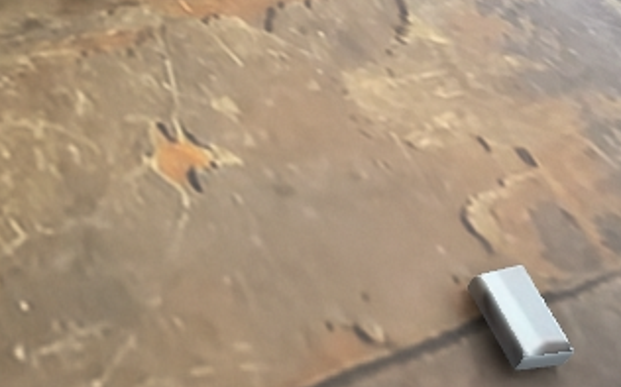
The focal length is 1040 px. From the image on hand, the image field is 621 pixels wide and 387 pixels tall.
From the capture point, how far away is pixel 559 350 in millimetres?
287

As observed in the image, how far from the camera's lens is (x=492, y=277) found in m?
0.296

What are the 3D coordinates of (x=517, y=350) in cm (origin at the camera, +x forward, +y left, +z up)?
(28.3, -5.5, -4.2)

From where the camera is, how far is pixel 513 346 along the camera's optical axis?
284 millimetres

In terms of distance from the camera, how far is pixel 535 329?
0.289m

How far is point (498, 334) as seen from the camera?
0.949 ft

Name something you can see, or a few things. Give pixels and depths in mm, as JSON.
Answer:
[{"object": "small whitish block", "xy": [519, 315], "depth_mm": 291}]

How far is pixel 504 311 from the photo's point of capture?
29.0 centimetres

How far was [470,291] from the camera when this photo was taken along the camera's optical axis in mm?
298

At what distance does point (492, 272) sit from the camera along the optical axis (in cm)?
29.9

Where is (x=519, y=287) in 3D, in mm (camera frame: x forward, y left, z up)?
(297, -59, -27)
